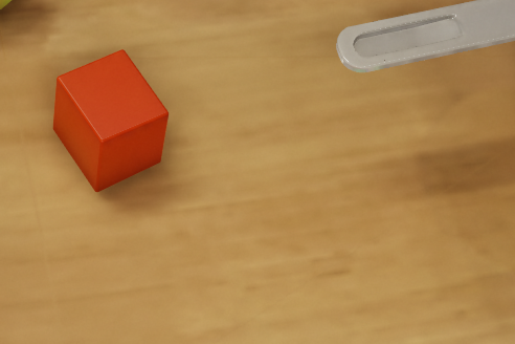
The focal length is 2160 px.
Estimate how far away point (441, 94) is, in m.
0.832
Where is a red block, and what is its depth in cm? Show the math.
Pixel: (121, 124)
Edges: (76, 69), (143, 169)
Span in pixels = √((143 - 76)² + (169 - 69)²) = 120 px
Real span ≈ 4.5 cm
Depth = focal length × real span / span in pixels = 2160 × 4.5 / 120 = 81.0 cm
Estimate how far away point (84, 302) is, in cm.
75.7
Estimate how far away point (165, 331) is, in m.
0.756
